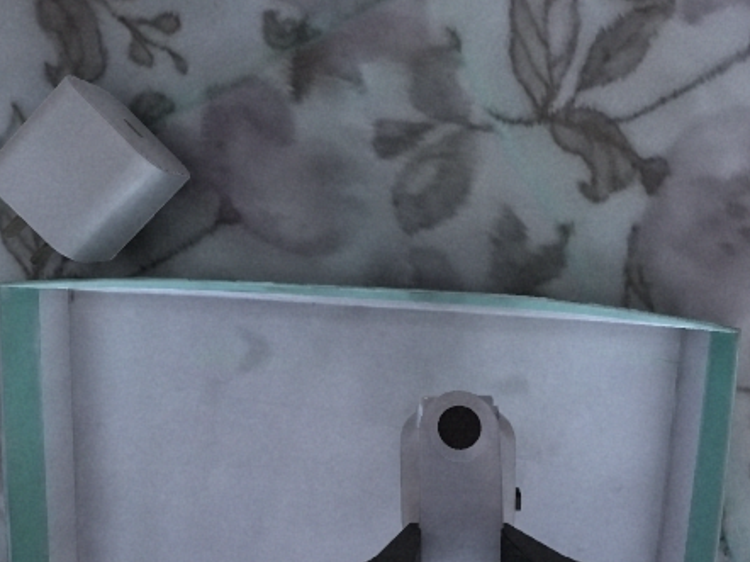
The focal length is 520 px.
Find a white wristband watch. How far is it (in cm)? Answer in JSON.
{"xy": [474, 493], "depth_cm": 11.7}
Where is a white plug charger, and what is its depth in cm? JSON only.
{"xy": [95, 163], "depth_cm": 16.1}
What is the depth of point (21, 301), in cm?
17.2
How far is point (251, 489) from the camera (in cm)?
20.2
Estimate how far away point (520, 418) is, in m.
0.196
